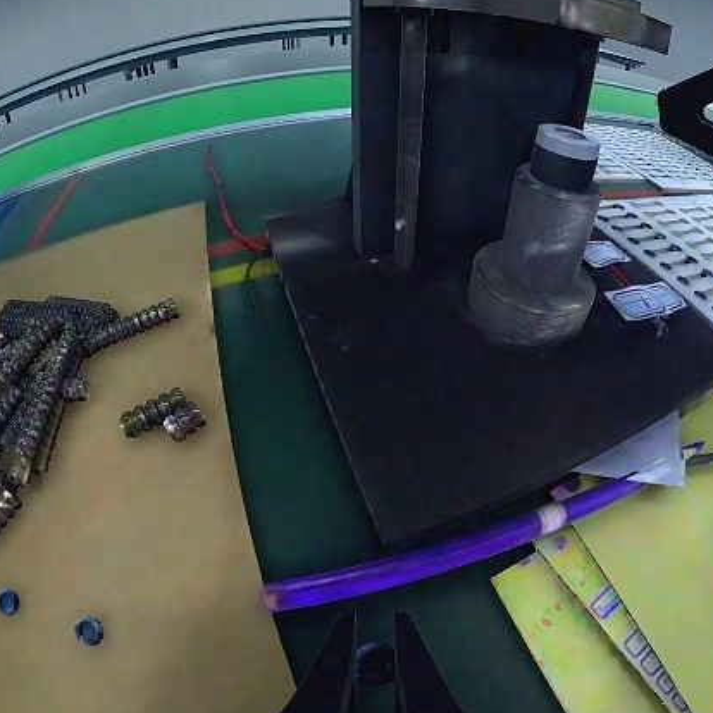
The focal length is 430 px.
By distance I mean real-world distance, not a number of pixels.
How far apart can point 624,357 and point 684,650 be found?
0.126 meters

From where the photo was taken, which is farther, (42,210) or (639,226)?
(42,210)

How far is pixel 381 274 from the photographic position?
0.210m

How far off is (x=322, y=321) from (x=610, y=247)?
18.1cm

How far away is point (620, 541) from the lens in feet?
0.389

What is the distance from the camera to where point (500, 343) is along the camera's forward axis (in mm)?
175

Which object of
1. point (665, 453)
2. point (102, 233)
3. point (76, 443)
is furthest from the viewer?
point (102, 233)

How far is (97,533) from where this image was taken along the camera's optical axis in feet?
0.432

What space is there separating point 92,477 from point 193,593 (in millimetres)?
67

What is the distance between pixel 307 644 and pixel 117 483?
0.310ft

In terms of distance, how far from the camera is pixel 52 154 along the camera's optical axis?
0.514 m

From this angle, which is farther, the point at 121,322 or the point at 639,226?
the point at 639,226

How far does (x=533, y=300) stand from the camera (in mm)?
165

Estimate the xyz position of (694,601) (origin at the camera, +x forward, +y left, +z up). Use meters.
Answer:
(0.095, -0.112, -0.084)

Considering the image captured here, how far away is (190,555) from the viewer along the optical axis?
0.129 metres

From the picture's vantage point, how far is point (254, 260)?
0.249 metres

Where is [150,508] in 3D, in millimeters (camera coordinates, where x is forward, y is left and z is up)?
(140, 77, -57)
